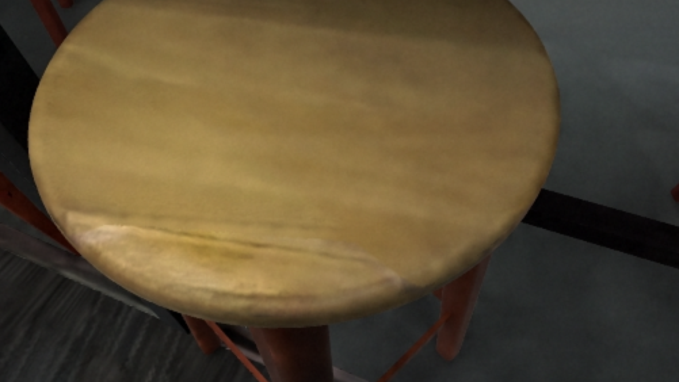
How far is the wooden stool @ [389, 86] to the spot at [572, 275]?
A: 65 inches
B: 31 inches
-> B
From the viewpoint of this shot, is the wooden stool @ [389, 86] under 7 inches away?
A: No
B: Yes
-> A
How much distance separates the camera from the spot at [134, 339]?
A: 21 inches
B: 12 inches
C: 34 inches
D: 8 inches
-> C
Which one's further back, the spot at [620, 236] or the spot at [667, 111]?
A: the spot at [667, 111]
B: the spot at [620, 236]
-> A
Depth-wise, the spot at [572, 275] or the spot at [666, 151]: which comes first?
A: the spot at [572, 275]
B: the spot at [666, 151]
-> A
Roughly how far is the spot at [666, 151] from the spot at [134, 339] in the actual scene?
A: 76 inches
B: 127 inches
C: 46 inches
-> C
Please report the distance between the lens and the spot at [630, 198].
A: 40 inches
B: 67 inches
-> A
